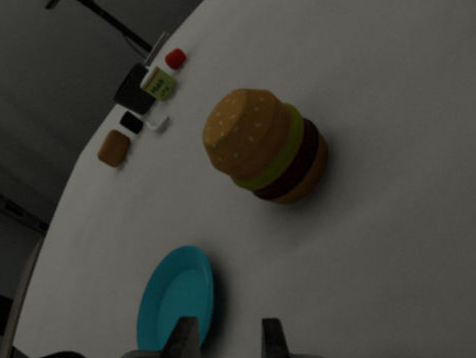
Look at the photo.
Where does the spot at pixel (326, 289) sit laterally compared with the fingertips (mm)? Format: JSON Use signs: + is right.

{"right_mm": 43}

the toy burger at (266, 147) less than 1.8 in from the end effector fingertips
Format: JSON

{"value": false}

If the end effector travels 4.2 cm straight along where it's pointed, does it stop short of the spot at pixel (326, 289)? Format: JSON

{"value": false}

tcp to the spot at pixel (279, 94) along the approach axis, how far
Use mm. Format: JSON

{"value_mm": 135}

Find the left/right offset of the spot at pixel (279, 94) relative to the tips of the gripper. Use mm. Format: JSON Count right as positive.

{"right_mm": 33}

